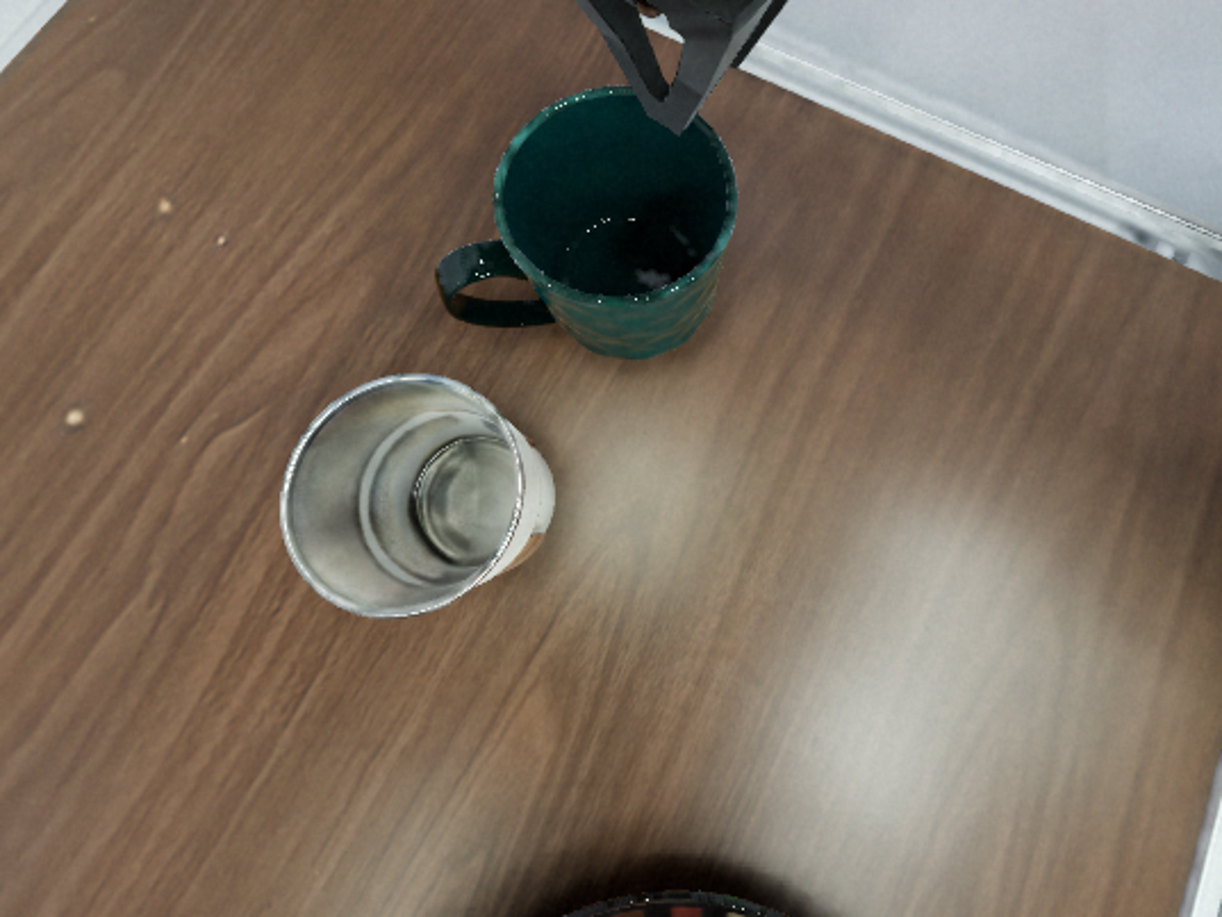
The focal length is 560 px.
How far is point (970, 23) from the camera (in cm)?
30.5
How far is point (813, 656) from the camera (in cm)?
25.2
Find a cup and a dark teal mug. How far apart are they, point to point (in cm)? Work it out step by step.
Cup: at (460, 513), depth ≈ 24.9 cm
Dark teal mug: at (615, 249), depth ≈ 28.4 cm
Difference in the image plane ≈ 14.2 cm
Depth difference = 28.4 - 24.9 = 3.5 cm
Total distance = √(difference in the image plane² + depth difference²) = √(14.2² + 3.5²) = 14.6 cm
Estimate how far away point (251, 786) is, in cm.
23.5
